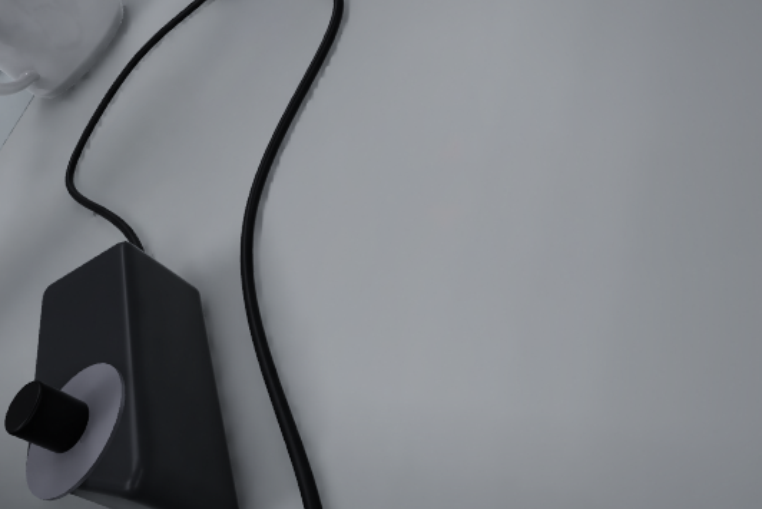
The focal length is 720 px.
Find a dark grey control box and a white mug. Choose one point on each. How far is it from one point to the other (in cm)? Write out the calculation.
Dark grey control box: at (143, 331), depth ≈ 17.4 cm
White mug: at (63, 17), depth ≈ 38.7 cm
Offset across the image ≈ 18.7 cm
Depth offset = 38.7 - 17.4 = 21.3 cm
Straight-line distance = sqrt(offset across the image^2 + depth offset^2) = sqrt(18.7^2 + 21.3^2) = 28.3 cm
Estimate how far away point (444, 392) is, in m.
0.144
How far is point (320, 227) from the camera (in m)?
0.198
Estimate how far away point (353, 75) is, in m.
0.228
